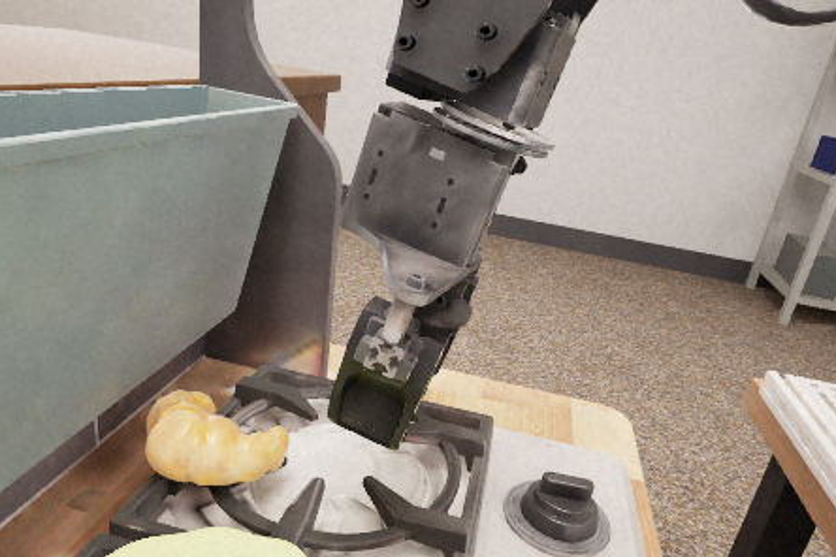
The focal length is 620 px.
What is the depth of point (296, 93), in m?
0.782
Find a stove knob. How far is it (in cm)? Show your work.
Location: (569, 514)
Endpoints: (519, 499), (598, 514)
Apparent size = √((598 - 519)² + (514 - 499)²) = 80 px
True size ≈ 3.5 cm
Distance from the camera = focal length × true size / apparent size = 620 × 3.5 / 80 = 27.1 cm
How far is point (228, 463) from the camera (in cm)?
23.9
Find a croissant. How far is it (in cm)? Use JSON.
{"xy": [223, 446], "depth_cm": 24.0}
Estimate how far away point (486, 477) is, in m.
0.306
